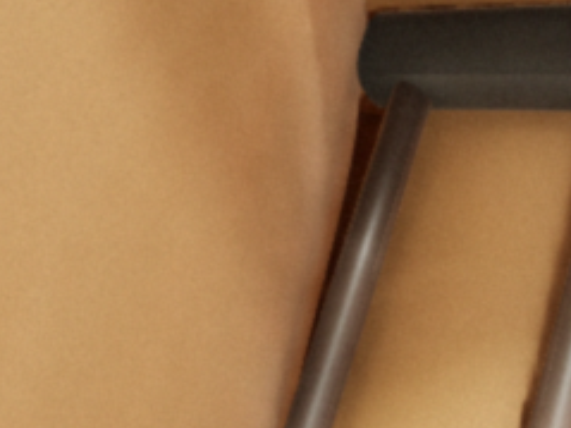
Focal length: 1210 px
The depth at the point at x=381, y=20 is 0.516 m.
Of the point at x=271, y=290 and the point at x=37, y=115, the camera is farther from the point at x=271, y=290.
Between the point at x=206, y=371 and the point at x=125, y=46, the one lying at greater depth is the point at x=206, y=371.
The point at x=244, y=46 appears at a camera distance of 0.372 m.
In this image, the depth of the point at x=185, y=304 is roughly 0.359 m.
The 3D distance between the point at x=125, y=46 and the point at x=37, y=115 comes to 0.036 m.
The point at x=271, y=290 and the point at x=185, y=304 sit about 0.062 m from each other.
